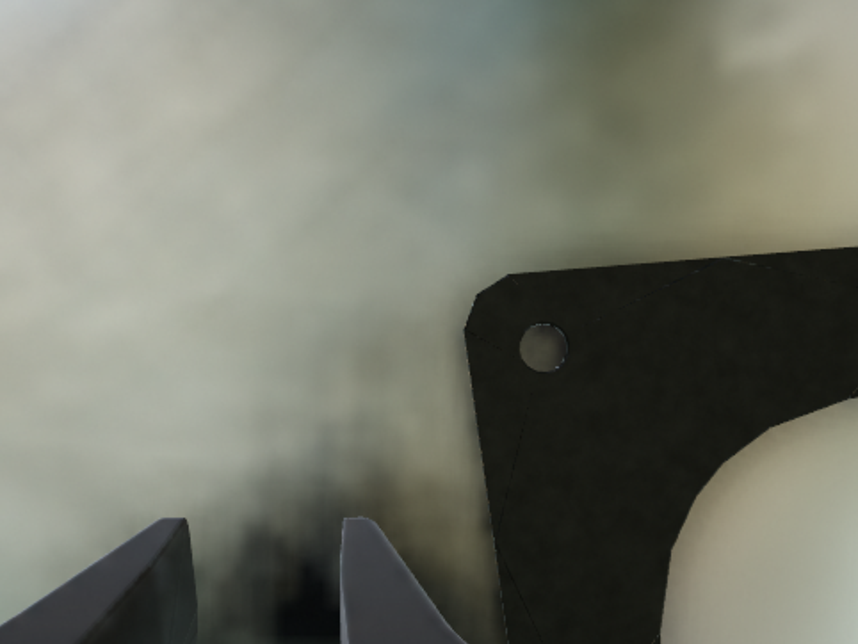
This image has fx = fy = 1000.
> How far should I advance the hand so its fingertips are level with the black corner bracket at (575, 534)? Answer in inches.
Roughly 0.9in.
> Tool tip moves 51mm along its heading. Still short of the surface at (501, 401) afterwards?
No.
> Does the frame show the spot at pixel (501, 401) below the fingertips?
No.
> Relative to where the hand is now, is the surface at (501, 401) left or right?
Right.
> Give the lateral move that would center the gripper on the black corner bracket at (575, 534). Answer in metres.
Right: 0.038m.
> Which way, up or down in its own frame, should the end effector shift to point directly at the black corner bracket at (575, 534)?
Down.
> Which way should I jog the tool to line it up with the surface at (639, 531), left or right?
Right.
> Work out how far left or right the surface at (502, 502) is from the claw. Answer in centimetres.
Right: 2.9cm.
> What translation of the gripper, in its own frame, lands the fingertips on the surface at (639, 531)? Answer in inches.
Right: 1.8in / down: 0.5in / forward: 0.9in.
